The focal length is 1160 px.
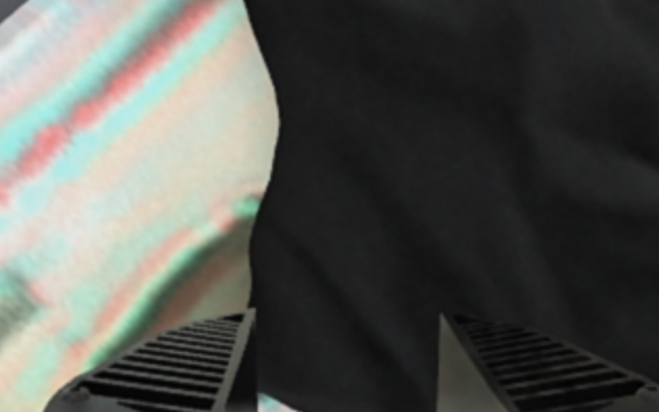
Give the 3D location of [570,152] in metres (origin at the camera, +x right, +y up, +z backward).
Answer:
(0.048, 0.010, -0.233)

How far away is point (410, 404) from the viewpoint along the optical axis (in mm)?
238

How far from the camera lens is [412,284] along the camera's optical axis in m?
0.238

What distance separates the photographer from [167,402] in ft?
0.497

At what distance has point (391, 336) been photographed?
23.7cm

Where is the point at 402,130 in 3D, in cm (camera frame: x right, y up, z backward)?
(1.4, 1.4, -22.5)

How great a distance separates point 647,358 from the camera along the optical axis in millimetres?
250

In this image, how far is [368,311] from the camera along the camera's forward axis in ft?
0.771

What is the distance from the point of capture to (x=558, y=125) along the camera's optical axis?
0.231 m

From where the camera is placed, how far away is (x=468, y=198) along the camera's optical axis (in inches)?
9.16

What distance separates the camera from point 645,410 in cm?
14.7
